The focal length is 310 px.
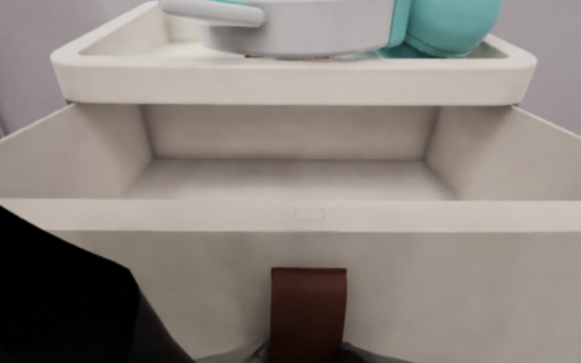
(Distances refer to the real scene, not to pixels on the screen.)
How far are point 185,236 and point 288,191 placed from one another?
0.149m

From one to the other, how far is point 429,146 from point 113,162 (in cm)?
24.2

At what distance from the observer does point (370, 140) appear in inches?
10.47

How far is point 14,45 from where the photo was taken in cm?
47.3

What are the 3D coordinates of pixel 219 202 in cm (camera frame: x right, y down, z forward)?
(-2.1, 0.6, 8.9)

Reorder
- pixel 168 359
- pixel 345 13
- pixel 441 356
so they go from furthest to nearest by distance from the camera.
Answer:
pixel 345 13 → pixel 441 356 → pixel 168 359

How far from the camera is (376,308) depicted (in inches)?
3.72

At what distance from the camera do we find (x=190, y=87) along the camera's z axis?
6.48 inches

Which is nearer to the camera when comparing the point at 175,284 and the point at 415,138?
the point at 175,284

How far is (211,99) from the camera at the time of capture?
0.551ft

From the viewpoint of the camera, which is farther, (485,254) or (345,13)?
(345,13)

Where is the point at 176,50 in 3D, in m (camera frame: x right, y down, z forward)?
(-0.101, -0.115, 0.277)

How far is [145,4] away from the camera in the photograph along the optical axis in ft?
0.947

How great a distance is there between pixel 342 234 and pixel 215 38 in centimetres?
15.3

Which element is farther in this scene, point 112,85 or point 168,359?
point 112,85

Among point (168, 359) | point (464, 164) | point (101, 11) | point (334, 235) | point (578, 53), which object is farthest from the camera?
point (101, 11)

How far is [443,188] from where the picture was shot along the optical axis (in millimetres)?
235

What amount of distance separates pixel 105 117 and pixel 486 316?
0.727 ft

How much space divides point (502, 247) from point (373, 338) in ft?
0.157

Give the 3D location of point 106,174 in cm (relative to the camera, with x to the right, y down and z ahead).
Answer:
(-11.7, -0.4, 19.5)

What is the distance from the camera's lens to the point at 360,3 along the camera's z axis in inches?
6.10

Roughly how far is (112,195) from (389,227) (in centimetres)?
18.5

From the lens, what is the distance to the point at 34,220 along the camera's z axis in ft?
0.262
